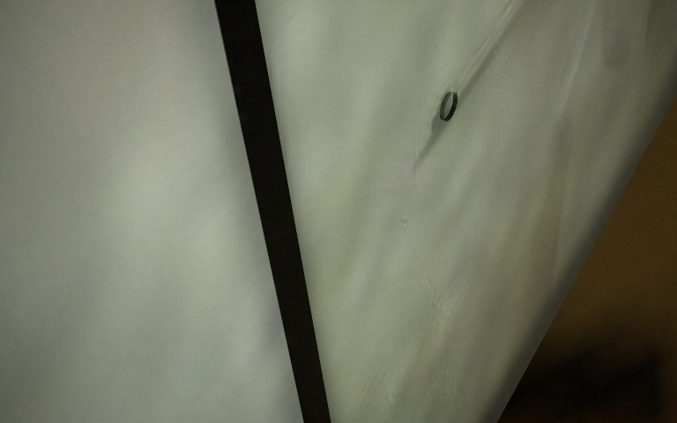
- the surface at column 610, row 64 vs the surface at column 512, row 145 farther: the surface at column 610, row 64
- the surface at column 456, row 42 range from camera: 1.91 meters
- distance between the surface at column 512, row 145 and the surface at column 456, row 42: 0.45 meters
